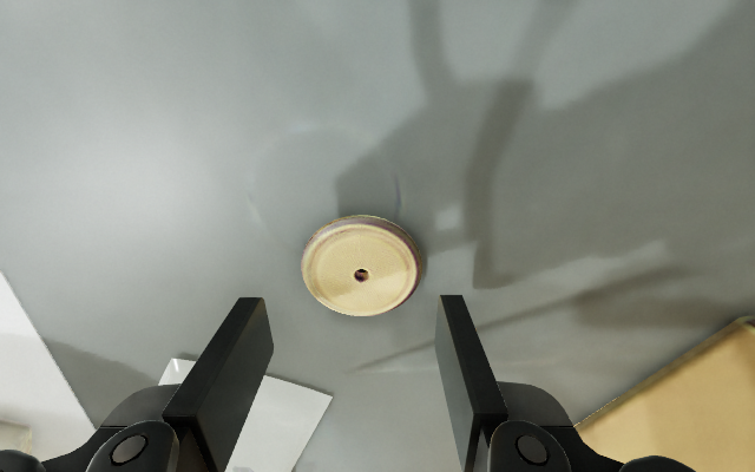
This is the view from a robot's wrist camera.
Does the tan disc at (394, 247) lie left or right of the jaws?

Right for the tan disc at (394, 247).

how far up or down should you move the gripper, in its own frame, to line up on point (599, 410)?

The gripper should go 7.5cm down.

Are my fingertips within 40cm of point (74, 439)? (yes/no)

Yes.

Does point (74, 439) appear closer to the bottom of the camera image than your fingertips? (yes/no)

Yes.

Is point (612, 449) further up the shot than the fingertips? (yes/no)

No.

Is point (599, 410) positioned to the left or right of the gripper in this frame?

Easy: right.

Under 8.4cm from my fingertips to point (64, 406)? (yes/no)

No.

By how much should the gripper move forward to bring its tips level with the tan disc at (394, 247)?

Close to 1.0cm.

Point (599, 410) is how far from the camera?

That's 15.1cm.

